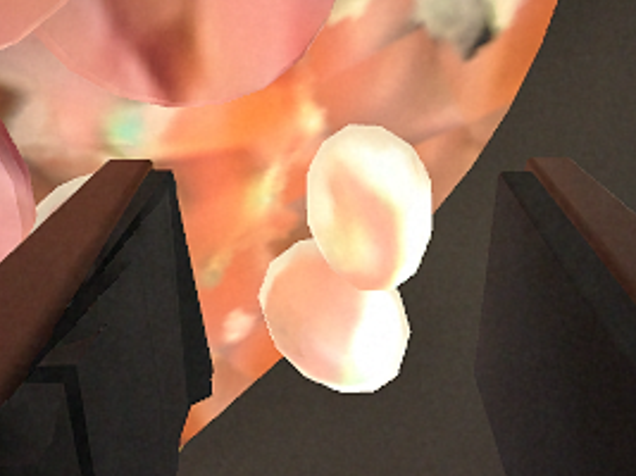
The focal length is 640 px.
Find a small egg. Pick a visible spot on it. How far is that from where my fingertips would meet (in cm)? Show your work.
Where the fingertips would meet: pixel (340, 281), depth ≈ 6.7 cm
Small egg: pixel (353, 172), depth ≈ 9.1 cm
Ahead = object depth - fingertip depth = 9.1 - 6.7 = 2.4 cm
Right of the fingertips ≈ 0.2 cm
Down from the fingertips ≈ -1.3 cm
Total distance = √(ahead² + right² + down²) = √(2.4² + 0.2² + (-1.3)²) = 2.7 cm
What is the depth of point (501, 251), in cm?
6.1
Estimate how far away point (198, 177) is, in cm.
9.4
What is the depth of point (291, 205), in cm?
10.1
